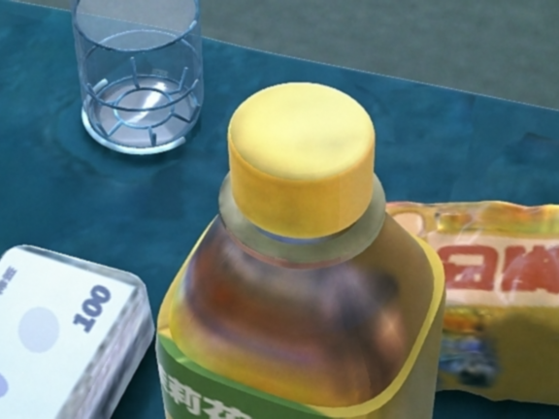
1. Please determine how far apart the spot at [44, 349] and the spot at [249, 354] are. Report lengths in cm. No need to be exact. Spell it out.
Seventeen centimetres.
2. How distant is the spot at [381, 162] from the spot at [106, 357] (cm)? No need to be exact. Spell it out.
Sixteen centimetres.
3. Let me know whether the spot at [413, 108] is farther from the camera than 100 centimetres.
No.
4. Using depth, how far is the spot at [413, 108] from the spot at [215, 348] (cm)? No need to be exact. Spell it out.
Twenty-nine centimetres.
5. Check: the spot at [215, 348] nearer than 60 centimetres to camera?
Yes.
